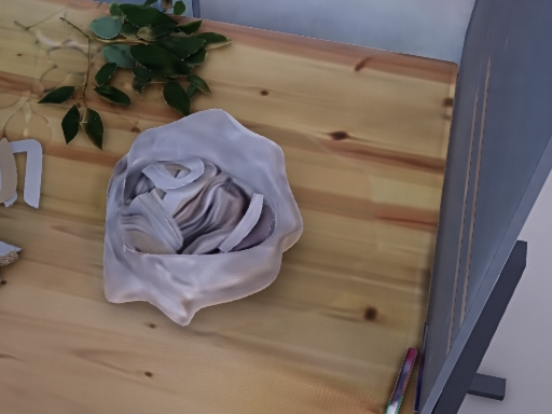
i need the depth for the white bag seen at (246,154)
(in feet) Digits only. 4.0
Verify: the spot at (480,278) has smaller depth from the camera than the green leafy branch seen at (159,68). (Y/N) Y
As seen in the photo, which lies farther from the camera: the spot at (81,402) or the spot at (424,109)? spot at (424,109)
Depth reading at the spot at (136,93) in feet? Digits only. 4.6
How far away does the spot at (215,19) sit from the point where this was shot in feet? Digits only. 5.2
How far into the scene is the spot at (174,109), counting from the camera in feet? Digits only. 4.6
What is the distance between the camera and the spot at (15,181) in feet? Digits only. 4.3
